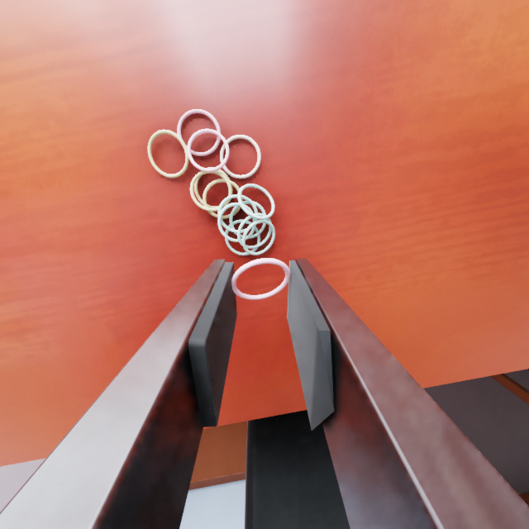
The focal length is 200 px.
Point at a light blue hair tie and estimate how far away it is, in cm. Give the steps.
Pixel: (272, 202)
Opposite edges: (241, 186), (270, 216)
Apparent span = sqrt((270 - 241)^2 + (216 - 186)^2) = 42 px
Actual span ≈ 2.1 cm
Depth = focal length * actual span / apparent span = 200 * 2.1 / 42 = 10.0 cm
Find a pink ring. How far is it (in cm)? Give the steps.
Pixel: (234, 280)
Opposite edges: (232, 285), (290, 271)
Apparent span = sqrt((290 - 232)^2 + (285 - 271)^2) = 60 px
Actual span ≈ 2.0 cm
Depth = focal length * actual span / apparent span = 200 * 2.0 / 60 = 6.7 cm
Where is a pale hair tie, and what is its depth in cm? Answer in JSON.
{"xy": [244, 176], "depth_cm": 10.4}
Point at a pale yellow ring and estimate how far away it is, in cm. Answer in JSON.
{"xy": [185, 148], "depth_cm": 9.8}
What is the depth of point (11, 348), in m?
0.130
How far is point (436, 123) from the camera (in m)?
0.104
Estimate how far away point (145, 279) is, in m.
0.121
